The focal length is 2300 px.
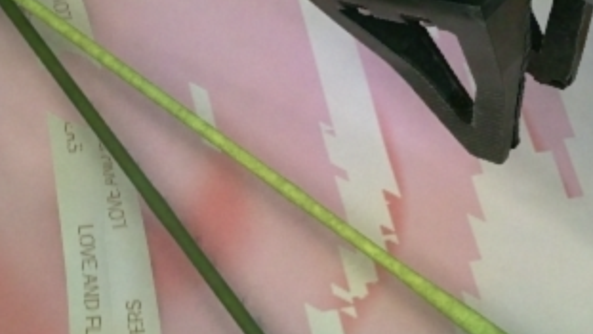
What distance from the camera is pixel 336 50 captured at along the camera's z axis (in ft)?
2.539

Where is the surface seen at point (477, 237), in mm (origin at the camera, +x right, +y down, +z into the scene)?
(57, 22, 726)

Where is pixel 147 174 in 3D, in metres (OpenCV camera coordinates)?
(-0.048, 0.002, 0.739)

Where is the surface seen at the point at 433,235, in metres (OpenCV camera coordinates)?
(0.043, 0.022, 0.726)

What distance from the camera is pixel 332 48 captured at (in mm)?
774

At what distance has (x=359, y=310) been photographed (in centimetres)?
70.7

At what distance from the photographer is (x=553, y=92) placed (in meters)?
0.765

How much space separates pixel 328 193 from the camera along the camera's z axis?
736 millimetres

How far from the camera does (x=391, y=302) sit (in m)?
0.709

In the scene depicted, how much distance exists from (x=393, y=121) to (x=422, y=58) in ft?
0.439

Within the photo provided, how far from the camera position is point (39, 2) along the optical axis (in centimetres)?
76.8

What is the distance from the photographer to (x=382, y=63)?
770 mm

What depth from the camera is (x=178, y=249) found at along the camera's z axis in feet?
2.372

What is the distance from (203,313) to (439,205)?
0.280 ft
